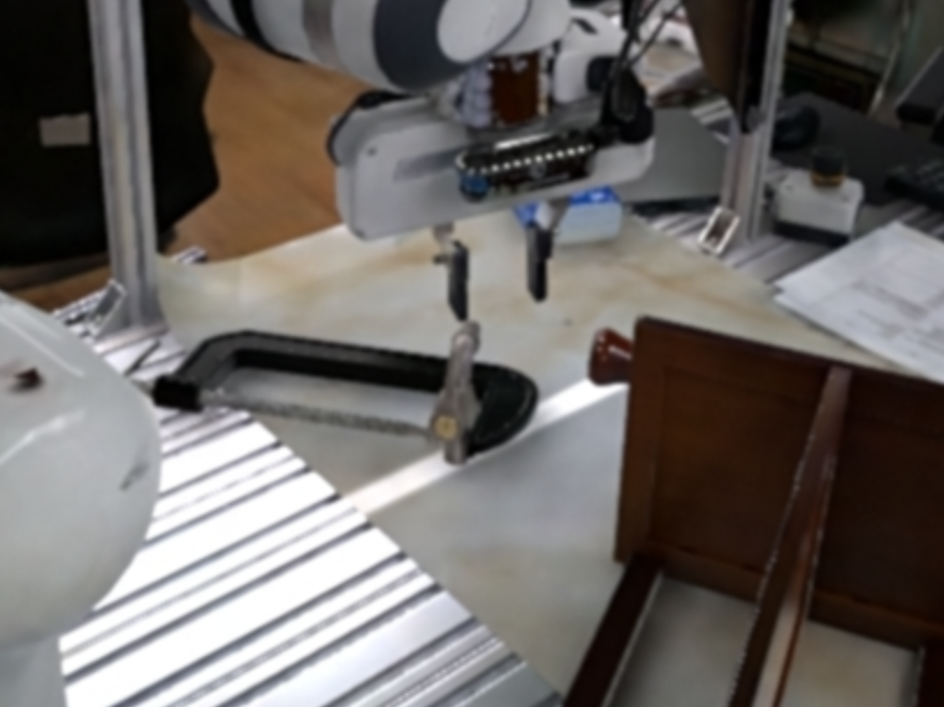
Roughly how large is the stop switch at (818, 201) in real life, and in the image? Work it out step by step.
Actual size ≈ 10.2 cm
Endpoints: (810, 243), (831, 146)
Apparent size = √((831 − 810)² + (243 − 146)²) = 99 px
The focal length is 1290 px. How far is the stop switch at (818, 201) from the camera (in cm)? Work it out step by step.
Distance from the camera = focal length × actual size ÷ apparent size = 1290 × 10.2 ÷ 99 = 132.9 cm
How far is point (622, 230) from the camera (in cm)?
134.7
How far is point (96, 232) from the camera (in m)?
2.105
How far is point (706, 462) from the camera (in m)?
0.841
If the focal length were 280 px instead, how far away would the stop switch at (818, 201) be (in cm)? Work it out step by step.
Distance from the camera = focal length × actual size ÷ apparent size = 280 × 10.2 ÷ 99 = 28.8 cm
